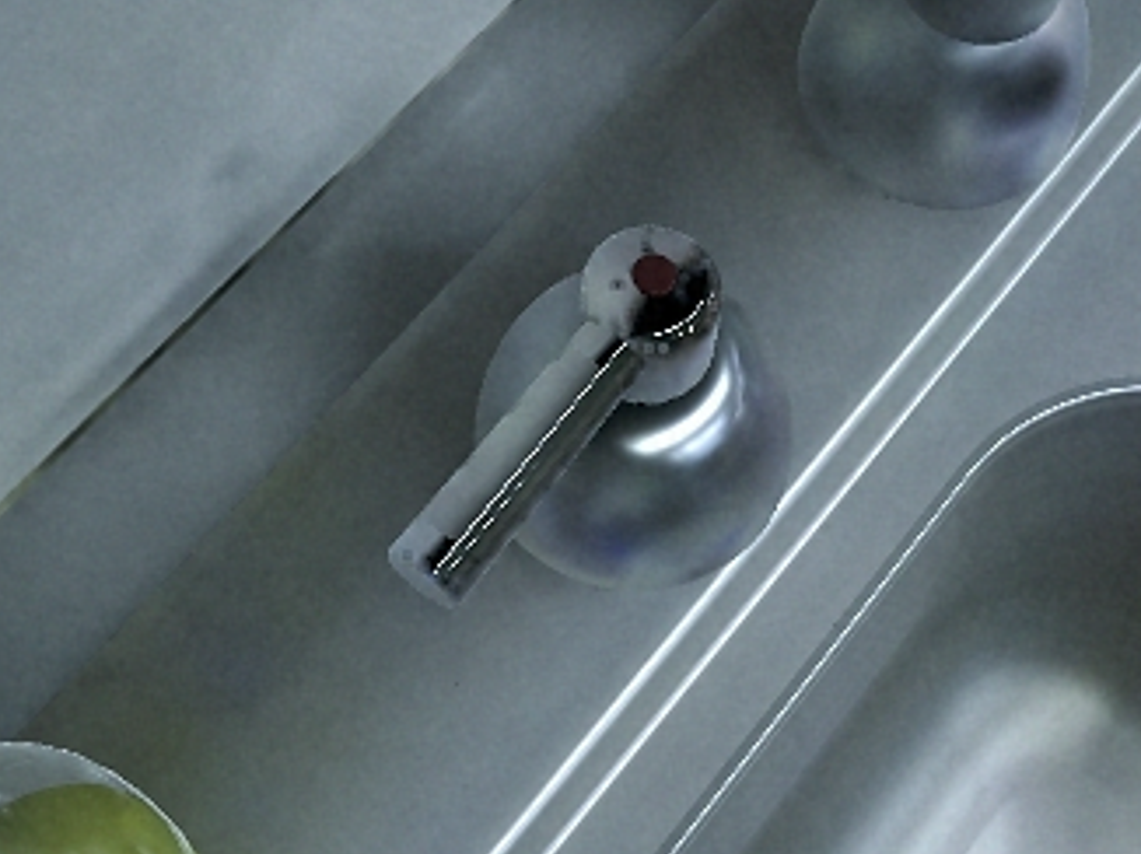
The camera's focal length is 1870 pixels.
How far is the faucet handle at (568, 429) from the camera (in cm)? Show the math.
True size ≈ 6.9 cm
Edges: (448, 605), (696, 243)
Apparent size = √((696 − 448)² + (605 − 243)²) = 439 px
Distance from the camera = focal length × true size / apparent size = 1870 × 6.9 / 439 = 29.4 cm
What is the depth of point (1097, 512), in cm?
42.9
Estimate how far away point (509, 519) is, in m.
0.28
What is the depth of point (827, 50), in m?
0.36
